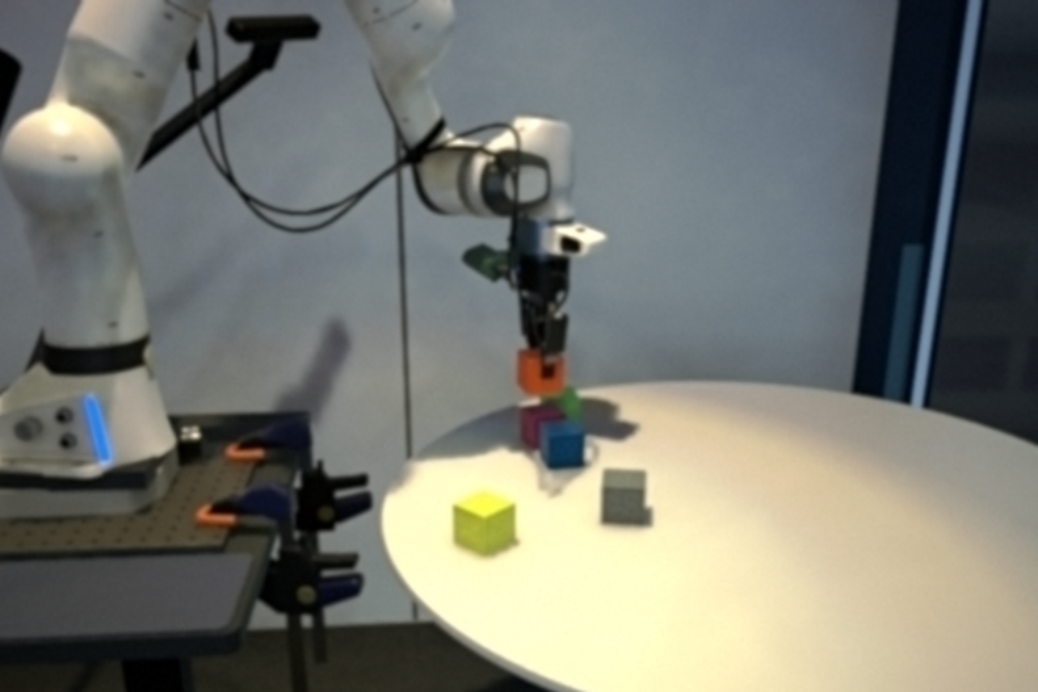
Input: is the yellow-green cube near (478, 531) over 0.11 m wide
[A] No
[B] Yes
Output: A
Input: How far back from the lens is the gray cube near (618, 502)?
[A] 2.87 m
[B] 1.91 m
[C] 0.85 m
[D] 1.28 m
Output: D
Input: Between the yellow-green cube near (478, 531) and the dark blue cube near (566, 448), which is further from where the shot was taken?
[A] the yellow-green cube
[B] the dark blue cube
Output: B
